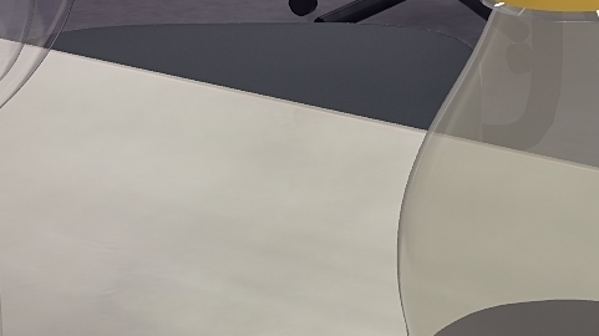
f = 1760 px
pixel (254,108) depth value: 66.7 cm.
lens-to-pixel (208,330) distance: 48.6 cm.
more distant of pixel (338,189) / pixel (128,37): Pixel (128,37).
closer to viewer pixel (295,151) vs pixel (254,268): Pixel (254,268).
